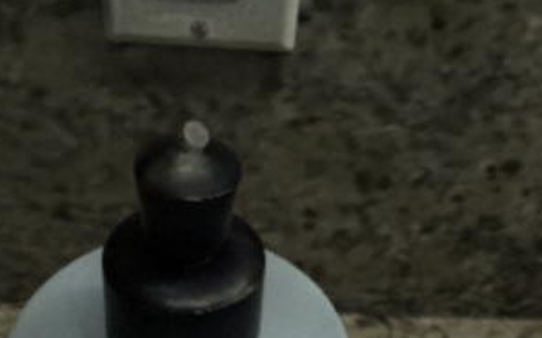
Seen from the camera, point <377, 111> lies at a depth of 29.9 centimeters.
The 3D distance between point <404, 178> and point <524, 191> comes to 5.6 centimeters.
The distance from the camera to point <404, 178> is 32.0 centimeters.
